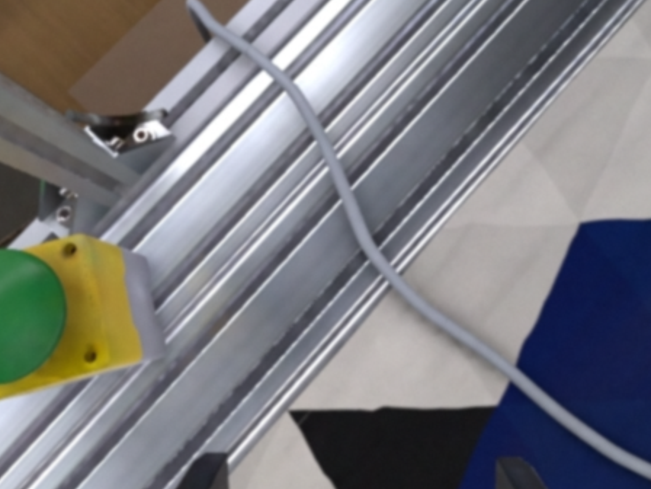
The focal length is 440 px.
Input: After a 28 cm push forward along its pointing axis, is the end effector still shy of the grey cord at (337, 176)? Reply YES or NO.
Output: NO
Input: Give the sideways, vertical and forward/back distances from the fingertips to the point at (182, 319).
Output: Left by 10.9 cm, up by 1.0 cm, forward by 15.0 cm
Input: Should the arm shift up or down, in the image from its camera, to be aimed at the grey cord at (337, 176)?
Output: Up
Input: Vertical offset of the push-button box at (51, 325) w.r.t. gripper axis, gripper frame.
Output: Up by 3.1 cm
Input: In this wrist-cam shot, is the push-button box at (51, 325) right of the fingers? Reply YES or NO.
Output: NO
